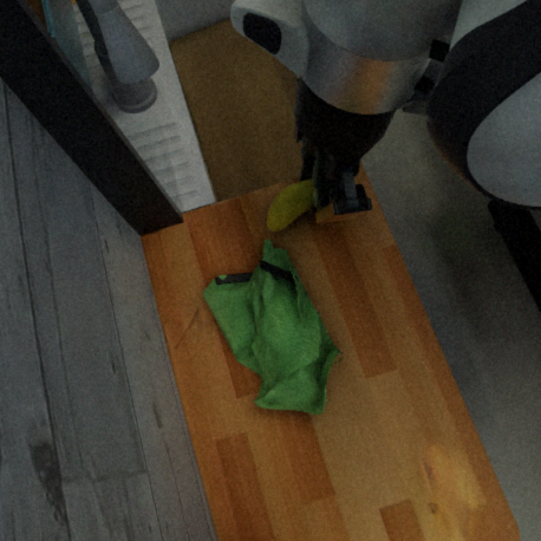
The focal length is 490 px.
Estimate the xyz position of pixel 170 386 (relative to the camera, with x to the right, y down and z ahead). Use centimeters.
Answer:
(-8.9, 10.6, 44.5)

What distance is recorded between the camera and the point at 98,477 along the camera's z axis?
262 millimetres

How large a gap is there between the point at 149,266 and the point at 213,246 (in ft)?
0.222

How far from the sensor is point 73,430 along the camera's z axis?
254mm

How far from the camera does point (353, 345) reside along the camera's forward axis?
46.1 centimetres

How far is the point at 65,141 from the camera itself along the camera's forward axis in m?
0.365

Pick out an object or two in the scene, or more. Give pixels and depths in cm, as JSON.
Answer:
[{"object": "yellow banana", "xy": [297, 202], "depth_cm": 48.6}, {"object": "green towel", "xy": [259, 311], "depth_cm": 46.2}, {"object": "grey tap", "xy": [131, 69], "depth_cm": 41.1}]

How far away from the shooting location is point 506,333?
100.8 cm

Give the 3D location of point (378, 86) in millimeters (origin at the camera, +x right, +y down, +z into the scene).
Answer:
(66, -112, 301)

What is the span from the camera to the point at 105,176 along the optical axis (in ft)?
1.362

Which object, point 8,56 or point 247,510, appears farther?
point 247,510

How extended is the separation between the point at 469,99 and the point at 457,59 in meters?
0.018

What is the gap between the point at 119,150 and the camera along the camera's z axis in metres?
0.391

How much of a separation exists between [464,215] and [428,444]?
2.618 feet

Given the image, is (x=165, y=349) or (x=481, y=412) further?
(x=481, y=412)

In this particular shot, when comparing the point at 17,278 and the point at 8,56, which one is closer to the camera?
the point at 17,278

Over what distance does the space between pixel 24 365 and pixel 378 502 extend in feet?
1.043

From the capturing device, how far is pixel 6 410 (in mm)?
203
